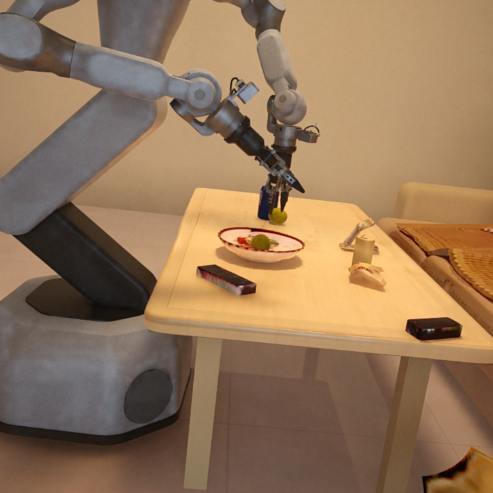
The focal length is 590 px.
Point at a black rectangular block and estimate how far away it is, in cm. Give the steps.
Position in the image: (440, 330)
Edges: (405, 330), (462, 327)
Size in the image = √((462 − 405)² + (330 − 327)²) = 57 px
True size ≈ 11.1 cm
Depth = focal length × true size ÷ size in the image = 590 × 11.1 ÷ 57 = 114.9 cm
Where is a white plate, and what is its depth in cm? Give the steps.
Position in the image: (226, 235)
Edges: (220, 240), (301, 250)
Size in the image = √((301 − 220)² + (250 − 240)²) = 82 px
True size ≈ 20.5 cm
Depth = focal length × true size ÷ size in the image = 590 × 20.5 ÷ 82 = 147.5 cm
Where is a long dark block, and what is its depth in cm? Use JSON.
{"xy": [240, 284], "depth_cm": 124.9}
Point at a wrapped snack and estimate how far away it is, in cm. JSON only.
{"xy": [365, 268], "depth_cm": 141.1}
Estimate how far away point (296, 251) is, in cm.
148.4
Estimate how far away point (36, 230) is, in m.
1.47
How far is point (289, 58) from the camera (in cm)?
169.2
